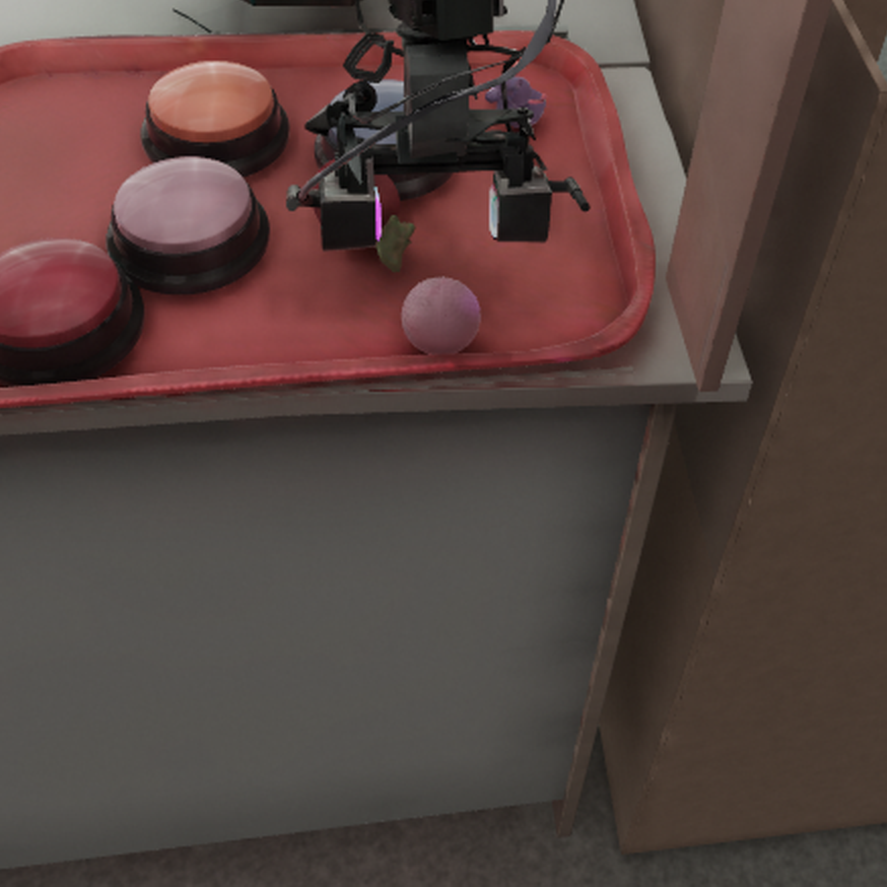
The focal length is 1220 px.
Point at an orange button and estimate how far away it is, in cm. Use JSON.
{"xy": [248, 130], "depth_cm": 72.5}
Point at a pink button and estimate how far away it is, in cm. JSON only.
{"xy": [163, 244], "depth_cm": 64.8}
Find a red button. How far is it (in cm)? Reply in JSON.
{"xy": [67, 333], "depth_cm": 60.3}
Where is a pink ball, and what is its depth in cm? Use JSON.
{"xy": [449, 325], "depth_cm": 62.7}
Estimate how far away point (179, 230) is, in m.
0.651
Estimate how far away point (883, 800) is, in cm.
118.2
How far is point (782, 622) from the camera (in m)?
0.873
